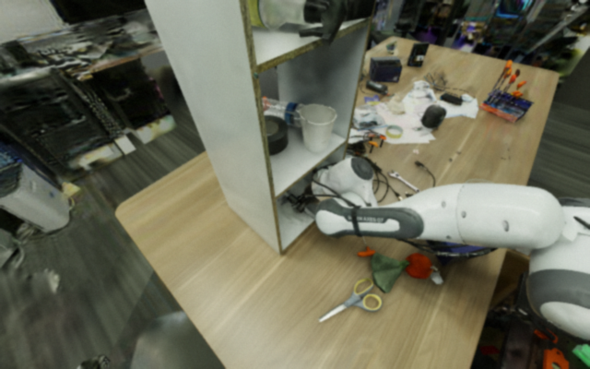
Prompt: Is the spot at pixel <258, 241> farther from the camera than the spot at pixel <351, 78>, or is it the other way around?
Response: The spot at pixel <258, 241>

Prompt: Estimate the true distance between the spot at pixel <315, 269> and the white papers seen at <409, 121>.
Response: 98.2 cm

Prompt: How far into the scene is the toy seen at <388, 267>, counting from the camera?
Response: 70.1 cm

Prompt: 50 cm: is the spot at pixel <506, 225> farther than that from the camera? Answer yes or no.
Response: No

